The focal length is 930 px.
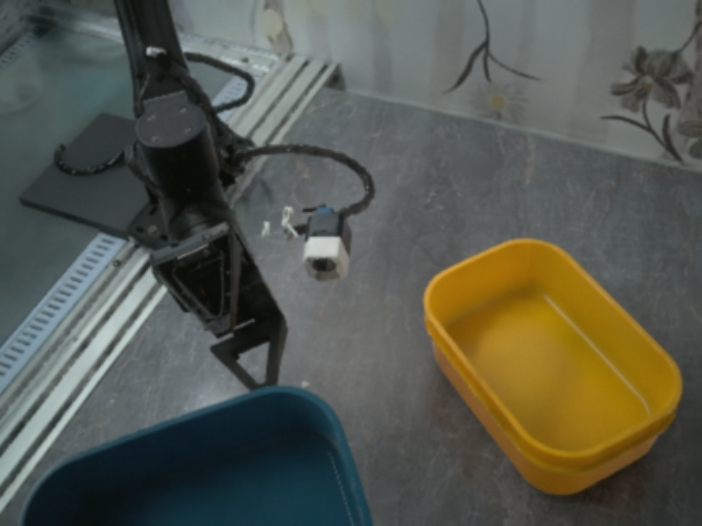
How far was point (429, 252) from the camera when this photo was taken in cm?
108.8

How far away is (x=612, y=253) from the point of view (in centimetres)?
106.8

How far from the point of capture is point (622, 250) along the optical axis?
1.070 meters

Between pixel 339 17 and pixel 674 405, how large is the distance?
0.724m

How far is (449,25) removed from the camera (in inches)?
48.05

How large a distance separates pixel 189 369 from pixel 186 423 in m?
0.325

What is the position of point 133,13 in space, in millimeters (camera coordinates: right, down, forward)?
(-191, -219, 816)

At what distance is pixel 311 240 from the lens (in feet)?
2.442

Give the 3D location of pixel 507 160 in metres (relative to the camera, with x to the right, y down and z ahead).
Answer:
(0.198, -0.130, 1.186)

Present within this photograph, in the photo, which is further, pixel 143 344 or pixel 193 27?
pixel 193 27

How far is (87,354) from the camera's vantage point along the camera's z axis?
3.338 feet

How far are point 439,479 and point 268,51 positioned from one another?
29.13 inches

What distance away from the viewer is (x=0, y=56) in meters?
1.411

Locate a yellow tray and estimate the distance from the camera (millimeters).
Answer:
(544,339), 957 millimeters

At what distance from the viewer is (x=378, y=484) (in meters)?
0.890

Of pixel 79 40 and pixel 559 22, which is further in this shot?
pixel 79 40

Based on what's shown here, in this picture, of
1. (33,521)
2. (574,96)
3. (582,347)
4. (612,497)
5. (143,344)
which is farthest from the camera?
(574,96)

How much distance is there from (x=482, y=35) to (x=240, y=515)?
29.40 inches
